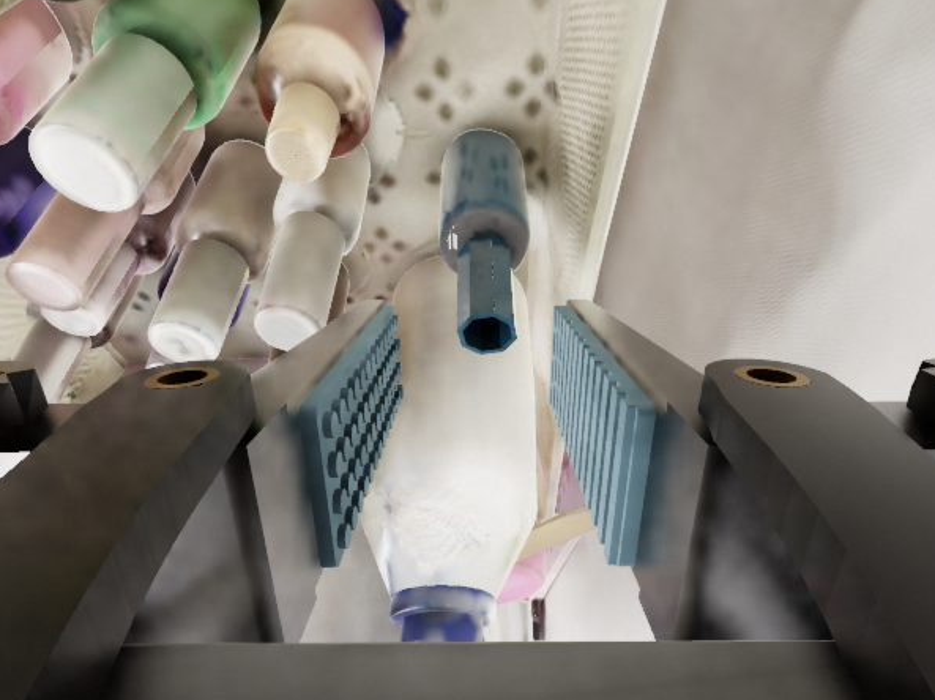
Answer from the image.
Does the TCP fall short of the green polish bottle at (216, 21) after 0.7 inches along its heading?
yep
Homework: in the wrist camera image, how far above or below the gripper axis is the green polish bottle at (216, 21)?
2.7 inches up
Q: lateral offset of the green polish bottle at (216, 21) from the end effector's fingertips.
2.4 inches left
Exercise: find the lateral displacement from the fingertips to the polish bottle at (324, 13).
1.4 inches left
How far from the camera would you say the blue polish bottle at (487, 221) is?
roughly 5.8 inches
What advance is still needed to bring the fingertips level with the point at (451, 156)?
roughly 3.0 inches
Need the left-right offset of the point at (494, 11) wrt the fingertips.
0.2 inches right
quick one: wrist camera frame, up or down for the fingers to point at the polish bottle at (324, 13)
up
